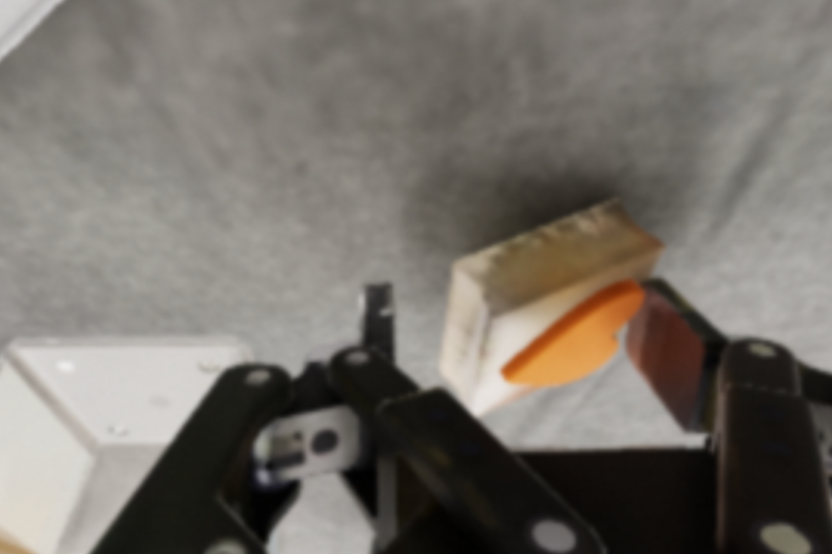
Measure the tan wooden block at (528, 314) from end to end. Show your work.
Actual size ≈ 5.7 cm
Edges: (442, 348), (655, 265)
Size in pixels = √((655 - 442)² + (348 - 265)²) = 229 px
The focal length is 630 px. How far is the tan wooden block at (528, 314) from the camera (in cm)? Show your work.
Distance = focal length · actual size / size in pixels = 630 · 5.7 / 229 = 15.7 cm
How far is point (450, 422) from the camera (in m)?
0.09
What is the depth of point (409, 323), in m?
0.21
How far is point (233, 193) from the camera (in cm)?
16.0
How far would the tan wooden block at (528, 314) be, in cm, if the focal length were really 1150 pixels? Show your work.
Distance = focal length · actual size / size in pixels = 1150 · 5.7 / 229 = 28.6 cm
